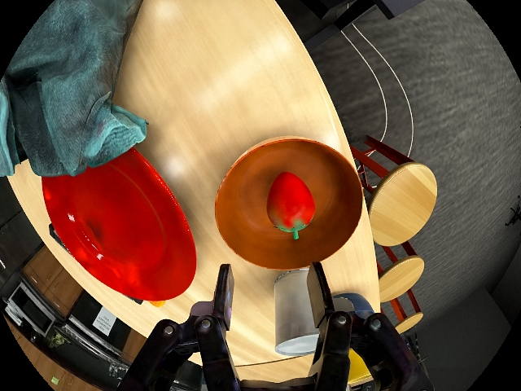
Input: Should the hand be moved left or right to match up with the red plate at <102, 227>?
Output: left
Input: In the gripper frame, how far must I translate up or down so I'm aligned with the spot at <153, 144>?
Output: 0.065 m up
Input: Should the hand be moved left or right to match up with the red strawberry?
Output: right
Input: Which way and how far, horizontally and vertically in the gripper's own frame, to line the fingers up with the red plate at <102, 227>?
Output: 0.225 m to the left, 0.037 m down
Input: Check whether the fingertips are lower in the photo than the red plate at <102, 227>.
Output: yes
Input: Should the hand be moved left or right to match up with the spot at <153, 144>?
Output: left
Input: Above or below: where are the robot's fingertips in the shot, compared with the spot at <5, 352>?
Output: above
